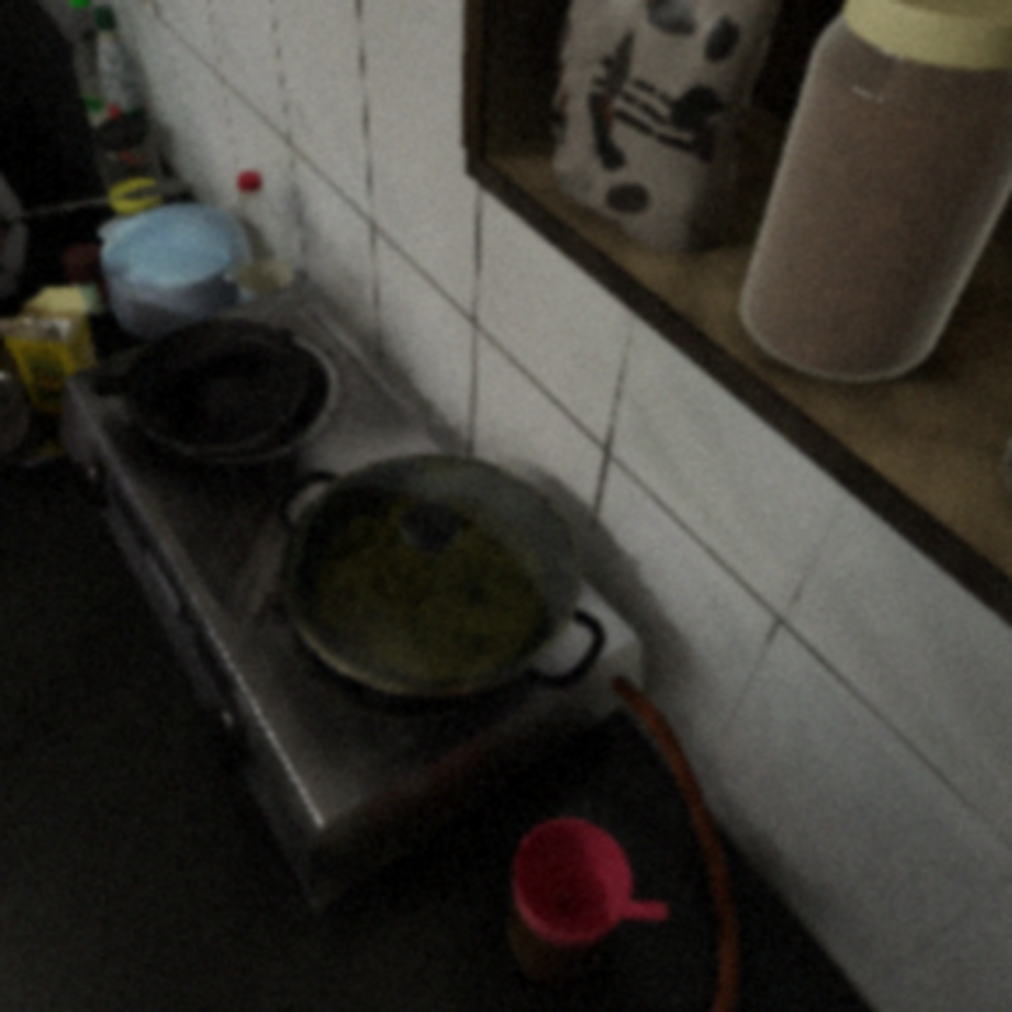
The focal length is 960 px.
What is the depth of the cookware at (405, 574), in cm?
80.6
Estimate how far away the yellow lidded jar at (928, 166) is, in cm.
32.1
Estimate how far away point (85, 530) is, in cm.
115.1
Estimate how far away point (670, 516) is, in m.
0.76
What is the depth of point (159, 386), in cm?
104.8
